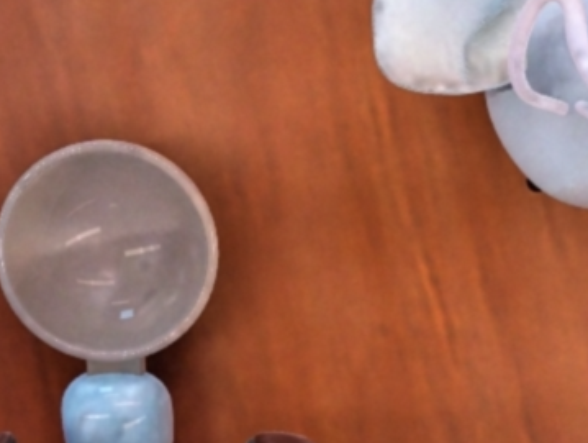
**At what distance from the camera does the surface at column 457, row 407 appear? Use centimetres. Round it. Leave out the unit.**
21

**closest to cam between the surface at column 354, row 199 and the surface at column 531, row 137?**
surface at column 531, row 137

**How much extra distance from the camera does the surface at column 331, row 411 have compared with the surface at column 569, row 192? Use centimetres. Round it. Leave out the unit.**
4

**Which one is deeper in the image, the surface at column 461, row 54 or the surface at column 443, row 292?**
surface at column 443, row 292

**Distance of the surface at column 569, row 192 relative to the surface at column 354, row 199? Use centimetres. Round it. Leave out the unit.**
4

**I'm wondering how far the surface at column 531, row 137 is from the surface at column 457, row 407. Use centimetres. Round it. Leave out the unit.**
6

